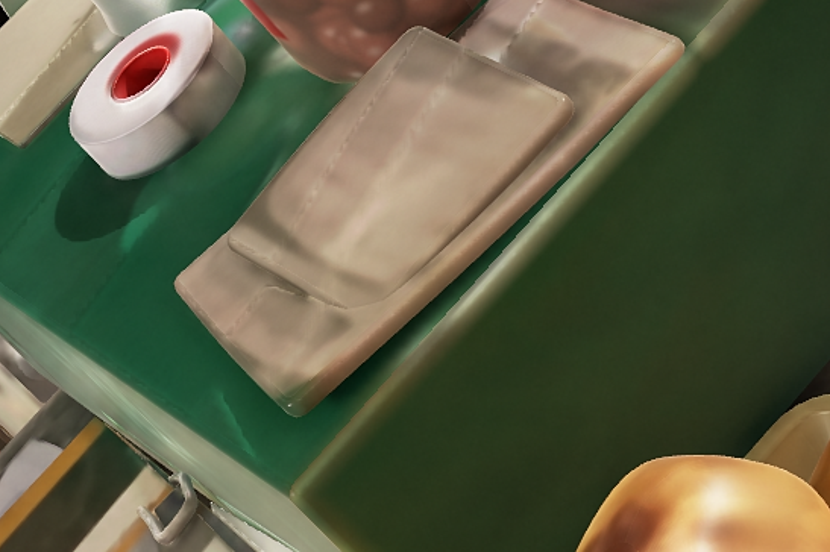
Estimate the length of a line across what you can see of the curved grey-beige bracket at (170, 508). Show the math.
Real size ~ 2.0 cm
Endpoints: (150, 529), (192, 488)
Size in pixels = sqrt((192 - 150)**2 + (529 - 488)**2) = 59 px
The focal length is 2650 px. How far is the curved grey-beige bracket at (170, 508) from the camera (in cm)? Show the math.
Distance from the camera = focal length * real size / size in pixels = 2650 * 2.0 / 59 = 89.8 cm
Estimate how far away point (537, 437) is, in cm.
76.7
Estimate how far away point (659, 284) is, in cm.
77.5
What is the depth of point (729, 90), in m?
0.771
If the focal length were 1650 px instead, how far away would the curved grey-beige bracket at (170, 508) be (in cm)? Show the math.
Distance from the camera = focal length * real size / size in pixels = 1650 * 2.0 / 59 = 55.9 cm
